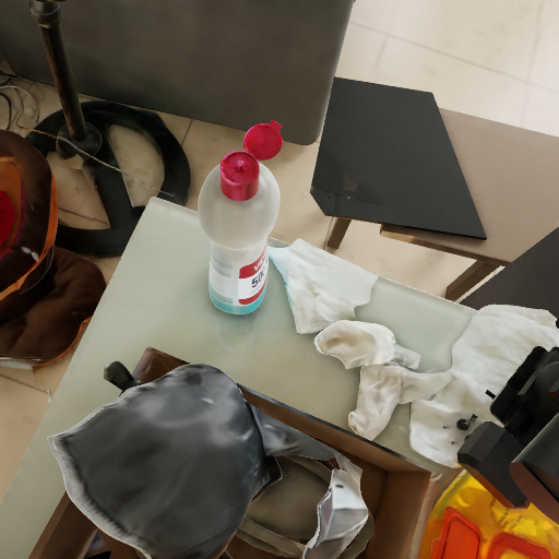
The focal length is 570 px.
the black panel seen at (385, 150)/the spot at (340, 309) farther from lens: the black panel seen at (385, 150)
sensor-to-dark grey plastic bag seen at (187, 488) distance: 40 centimeters
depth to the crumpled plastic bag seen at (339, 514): 44 centimeters
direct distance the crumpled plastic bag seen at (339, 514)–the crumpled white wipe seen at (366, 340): 18 centimeters
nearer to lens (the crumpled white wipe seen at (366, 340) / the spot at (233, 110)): the crumpled white wipe seen at (366, 340)
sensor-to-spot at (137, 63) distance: 140 centimeters
